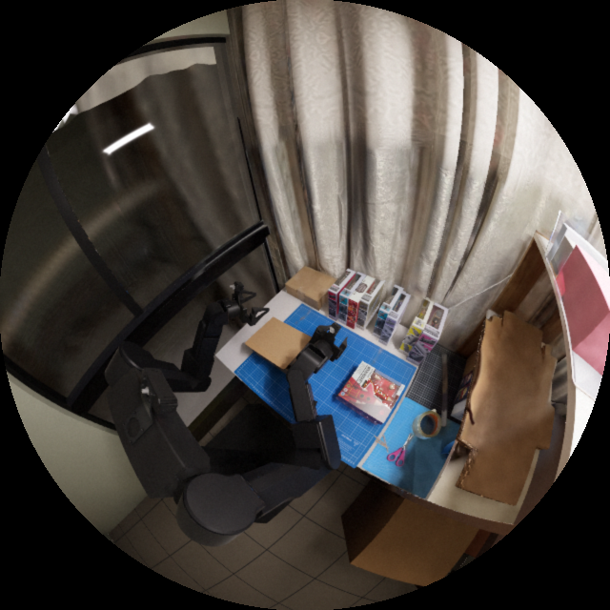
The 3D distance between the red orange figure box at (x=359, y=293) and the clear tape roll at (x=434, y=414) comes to twenty-one inches.
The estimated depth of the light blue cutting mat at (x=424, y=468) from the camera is nineteen inches.
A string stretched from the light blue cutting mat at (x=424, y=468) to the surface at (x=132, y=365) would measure thirty-six inches.
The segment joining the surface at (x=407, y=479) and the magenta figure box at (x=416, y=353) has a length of eighteen inches.
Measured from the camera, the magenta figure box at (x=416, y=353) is twenty-seven inches away.
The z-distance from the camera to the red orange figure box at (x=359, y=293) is thirty-one inches.
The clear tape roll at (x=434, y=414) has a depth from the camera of twenty-three inches.
